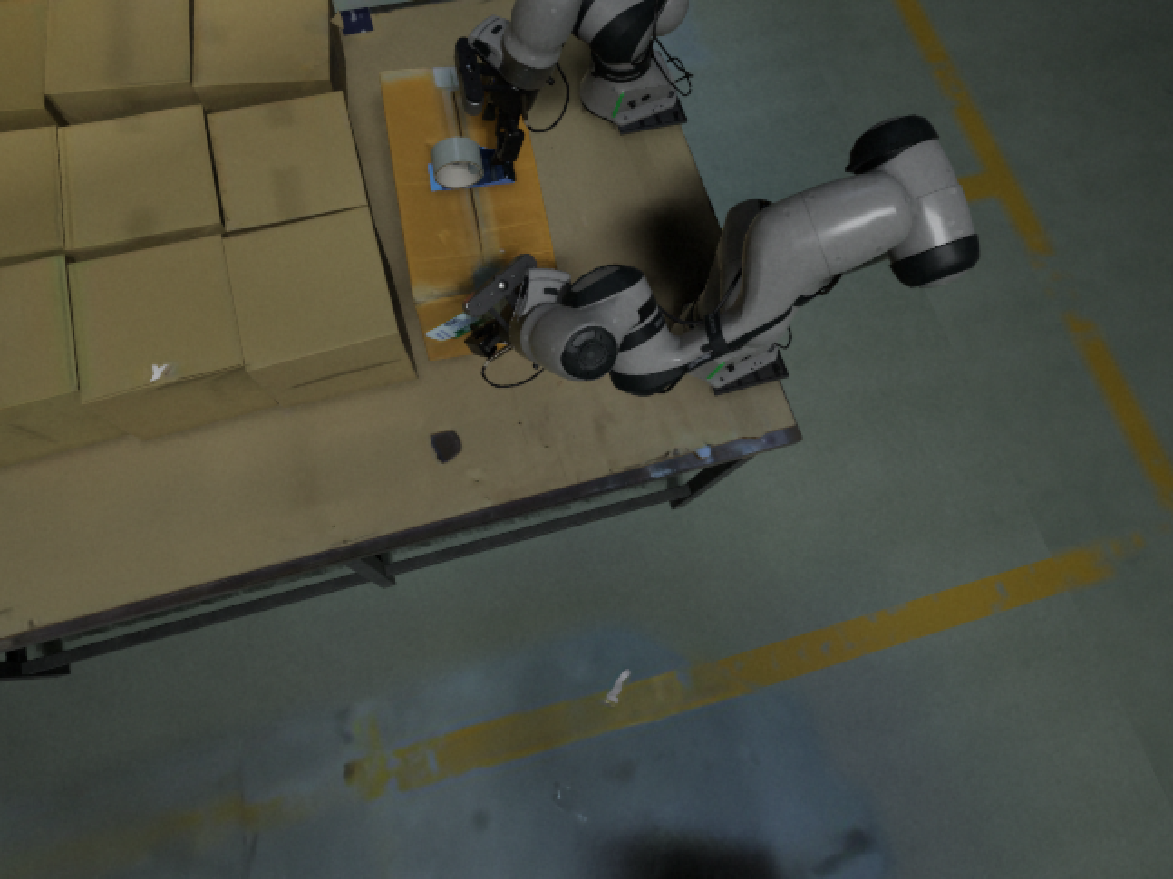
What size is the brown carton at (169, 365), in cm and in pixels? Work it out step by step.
Real size ≈ 34.1 cm
Endpoints: (138, 250), (186, 429)
Apparent size = sqrt((186 - 138)^2 + (429 - 250)^2) = 185 px
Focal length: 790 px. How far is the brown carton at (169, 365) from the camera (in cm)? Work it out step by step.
Distance = focal length * real size / apparent size = 790 * 34.1 / 185 = 145.6 cm
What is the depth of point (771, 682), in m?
2.297
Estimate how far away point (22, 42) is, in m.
1.490
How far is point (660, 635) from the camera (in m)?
2.320
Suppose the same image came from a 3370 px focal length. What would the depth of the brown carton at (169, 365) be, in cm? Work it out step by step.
Distance = focal length * real size / apparent size = 3370 * 34.1 / 185 = 621.2 cm
